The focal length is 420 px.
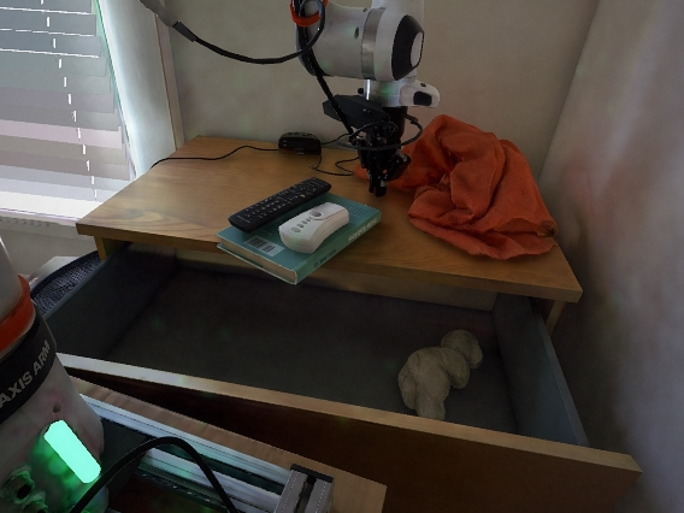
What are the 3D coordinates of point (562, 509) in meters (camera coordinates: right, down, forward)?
(0.257, 0.294, 0.511)

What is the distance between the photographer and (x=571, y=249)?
0.83 meters

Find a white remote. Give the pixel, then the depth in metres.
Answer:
(322, 217), 0.639 metres

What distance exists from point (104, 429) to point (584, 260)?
2.513ft

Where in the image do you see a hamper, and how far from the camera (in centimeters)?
(52,277), 114.8 centimeters

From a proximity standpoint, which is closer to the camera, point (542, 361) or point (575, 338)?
point (542, 361)

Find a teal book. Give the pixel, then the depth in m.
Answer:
(269,246), 0.629 m

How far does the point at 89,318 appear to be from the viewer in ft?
2.31

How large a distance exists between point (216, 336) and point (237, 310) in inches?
3.23

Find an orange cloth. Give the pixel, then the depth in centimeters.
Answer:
(455, 193), 71.5 centimeters

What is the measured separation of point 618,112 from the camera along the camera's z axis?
71.3cm

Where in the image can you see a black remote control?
(271,214)

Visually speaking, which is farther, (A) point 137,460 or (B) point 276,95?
(B) point 276,95

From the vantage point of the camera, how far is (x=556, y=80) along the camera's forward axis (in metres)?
0.93

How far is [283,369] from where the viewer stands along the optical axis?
0.76 m

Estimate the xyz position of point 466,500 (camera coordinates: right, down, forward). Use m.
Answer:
(0.152, 0.297, 0.532)

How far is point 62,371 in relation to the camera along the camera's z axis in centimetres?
32.3

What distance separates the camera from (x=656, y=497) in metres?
0.52

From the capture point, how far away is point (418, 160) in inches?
32.59

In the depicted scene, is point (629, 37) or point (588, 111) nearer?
point (629, 37)

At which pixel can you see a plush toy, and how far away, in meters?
(431,372), 0.691 meters

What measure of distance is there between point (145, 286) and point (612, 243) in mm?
852

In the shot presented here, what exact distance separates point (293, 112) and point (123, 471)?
34.68 inches
